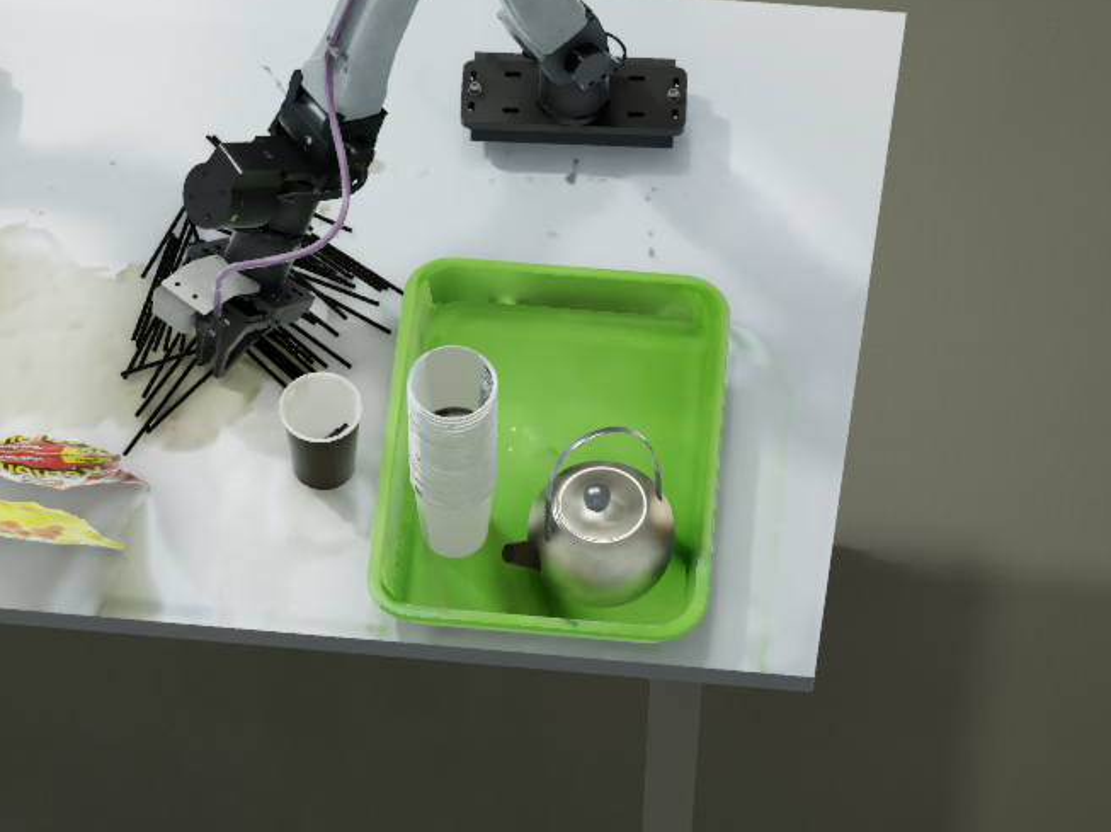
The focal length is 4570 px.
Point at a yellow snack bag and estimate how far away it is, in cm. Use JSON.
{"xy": [11, 521], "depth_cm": 376.8}
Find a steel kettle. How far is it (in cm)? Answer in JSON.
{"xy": [638, 560], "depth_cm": 374.7}
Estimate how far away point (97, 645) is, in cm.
465.7
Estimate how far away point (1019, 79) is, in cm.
503.7
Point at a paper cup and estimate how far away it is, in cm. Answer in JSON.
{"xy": [320, 414], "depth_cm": 388.7}
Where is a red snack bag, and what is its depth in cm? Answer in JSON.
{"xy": [58, 467], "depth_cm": 377.8}
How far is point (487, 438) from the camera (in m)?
3.70
